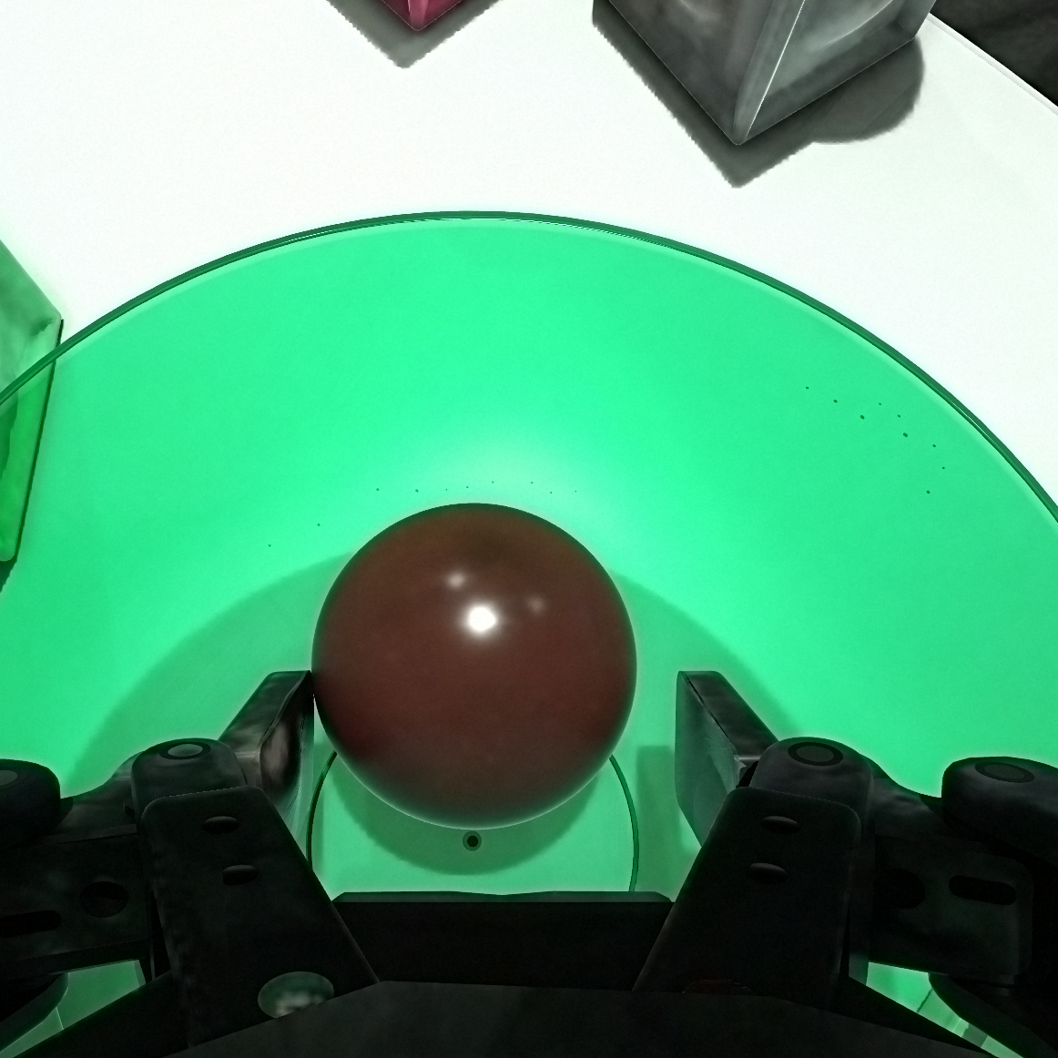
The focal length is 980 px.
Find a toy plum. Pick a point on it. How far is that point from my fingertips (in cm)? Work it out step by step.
Where the fingertips would meet: pixel (489, 718), depth ≈ 16.2 cm
Toy plum: pixel (461, 695), depth ≈ 13.7 cm
Forward = object depth - fingertip depth = 13.7 - 16.2 = -2.5 cm
Right of the fingertips ≈ -0.4 cm
Down from the fingertips ≈ -0.8 cm
Straight-line distance = √(forward² + right² + down²) = √((-2.5)² + (-0.4)² + (-0.8)²) = 2.7 cm
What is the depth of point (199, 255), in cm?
21.3
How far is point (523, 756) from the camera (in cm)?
14.0
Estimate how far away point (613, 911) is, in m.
0.083
